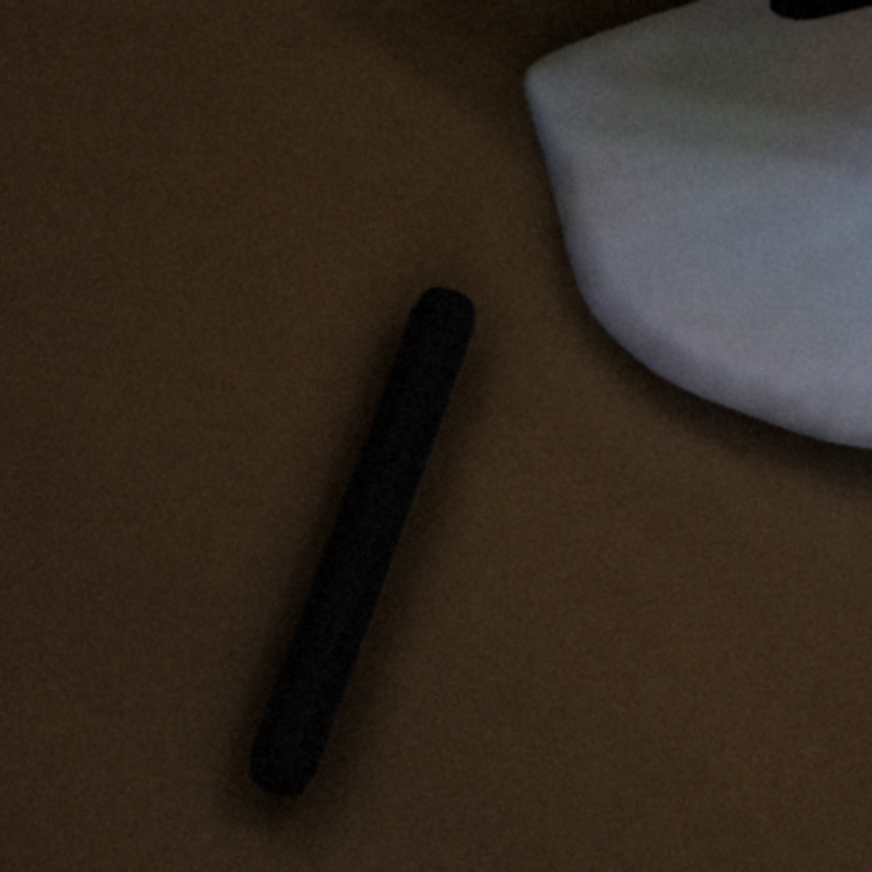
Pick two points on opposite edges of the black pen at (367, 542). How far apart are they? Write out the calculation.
Real size ≈ 1.1 cm
Opposite edges: (331, 529), (396, 553)
Size in the image = √((396 − 331)² + (553 − 529)²) = 69 px
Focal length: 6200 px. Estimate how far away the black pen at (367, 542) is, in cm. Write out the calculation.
Distance = focal length × real size ÷ size in the image = 6200 × 1.1 ÷ 69 = 98.8 cm
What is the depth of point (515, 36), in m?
1.014
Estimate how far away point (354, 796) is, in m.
0.950
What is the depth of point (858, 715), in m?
0.961
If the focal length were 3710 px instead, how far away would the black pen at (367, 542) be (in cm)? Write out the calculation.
Distance = focal length × real size ÷ size in the image = 3710 × 1.1 ÷ 69 = 59.1 cm
